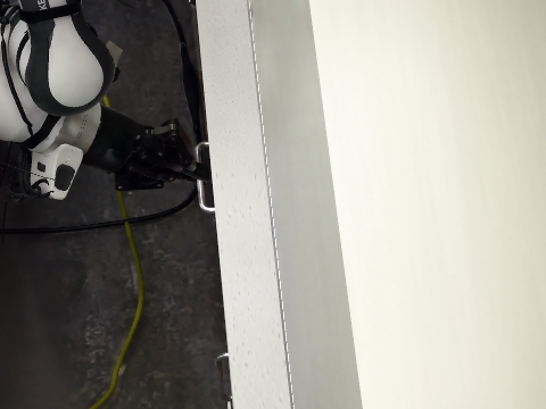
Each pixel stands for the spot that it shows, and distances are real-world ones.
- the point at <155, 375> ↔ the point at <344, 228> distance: 6.5 ft
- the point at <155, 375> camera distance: 11.1 ft
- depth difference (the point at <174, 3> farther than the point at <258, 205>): 4.4 ft
